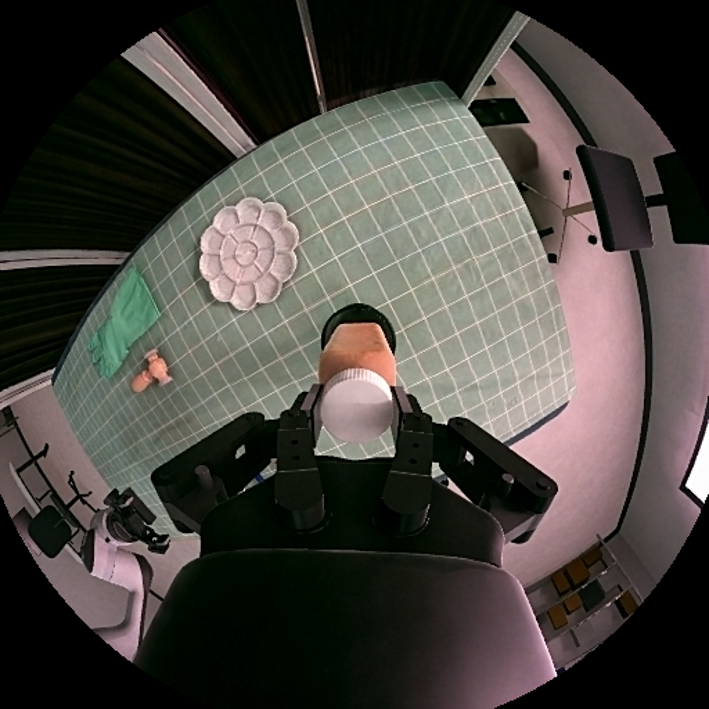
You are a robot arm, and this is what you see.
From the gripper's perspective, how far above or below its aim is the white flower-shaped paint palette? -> Approximately 4.7 in up.
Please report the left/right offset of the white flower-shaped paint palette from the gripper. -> It comes to 6.6 in to the left.
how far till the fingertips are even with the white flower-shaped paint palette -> Approximately 10.0 in.
